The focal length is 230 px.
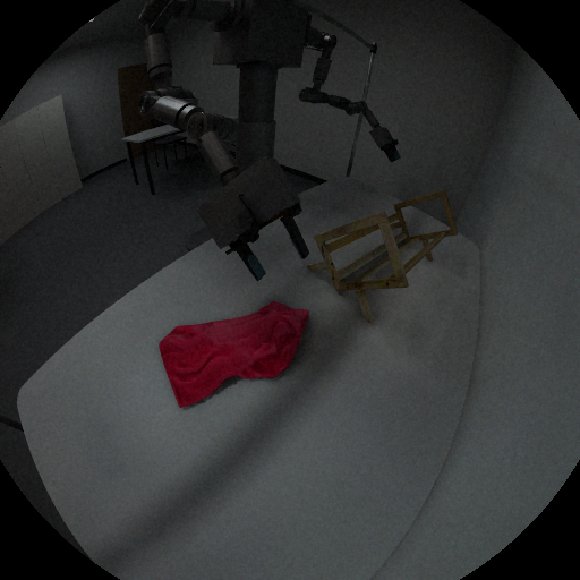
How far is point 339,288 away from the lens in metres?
0.54

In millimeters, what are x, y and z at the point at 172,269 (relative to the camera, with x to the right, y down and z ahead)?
(-312, -56, 561)

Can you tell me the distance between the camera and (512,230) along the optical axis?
519 millimetres

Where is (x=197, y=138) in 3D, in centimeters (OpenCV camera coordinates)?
(-15.7, -25.7, 31.4)

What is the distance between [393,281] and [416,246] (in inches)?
17.69

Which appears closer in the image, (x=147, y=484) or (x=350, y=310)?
(x=147, y=484)

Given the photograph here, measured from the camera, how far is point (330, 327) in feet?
1.60

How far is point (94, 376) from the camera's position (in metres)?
0.34

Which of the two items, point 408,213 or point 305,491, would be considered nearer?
point 305,491

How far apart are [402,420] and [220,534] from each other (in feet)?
1.26

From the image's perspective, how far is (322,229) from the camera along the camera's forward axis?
2.410 feet

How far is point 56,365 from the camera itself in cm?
32.7

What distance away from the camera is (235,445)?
0.32 m

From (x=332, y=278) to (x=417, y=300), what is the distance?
0.26 meters

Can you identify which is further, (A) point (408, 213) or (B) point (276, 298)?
(A) point (408, 213)

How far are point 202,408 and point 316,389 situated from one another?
21.0 centimetres

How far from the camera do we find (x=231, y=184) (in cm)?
32.1

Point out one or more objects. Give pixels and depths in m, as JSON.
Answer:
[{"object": "towel", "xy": [279, 339], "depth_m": 0.420}, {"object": "wooden rack", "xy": [368, 222], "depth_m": 0.392}]
